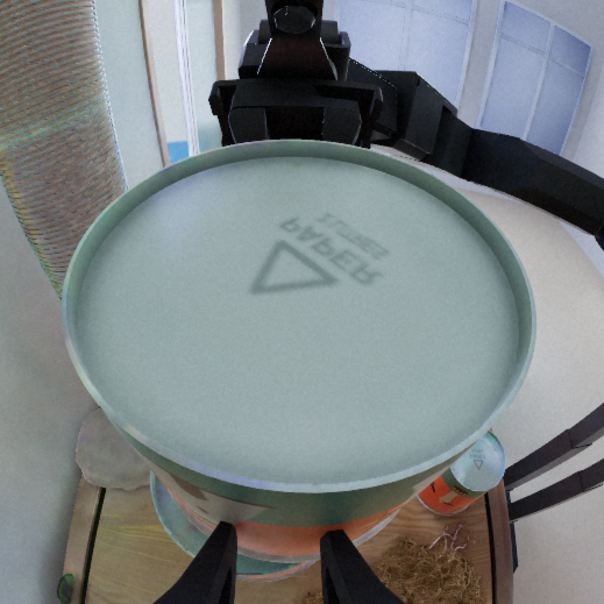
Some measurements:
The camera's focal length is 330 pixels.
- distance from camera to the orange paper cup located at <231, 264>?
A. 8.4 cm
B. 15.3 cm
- A
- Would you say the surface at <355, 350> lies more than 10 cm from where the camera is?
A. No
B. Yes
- A
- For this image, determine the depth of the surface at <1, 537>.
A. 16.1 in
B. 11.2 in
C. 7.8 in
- B
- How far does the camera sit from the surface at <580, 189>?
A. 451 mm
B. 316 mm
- B
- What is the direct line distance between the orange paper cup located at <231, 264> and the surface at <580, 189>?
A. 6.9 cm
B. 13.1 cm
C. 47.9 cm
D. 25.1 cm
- C
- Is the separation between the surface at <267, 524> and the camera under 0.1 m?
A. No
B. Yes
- B
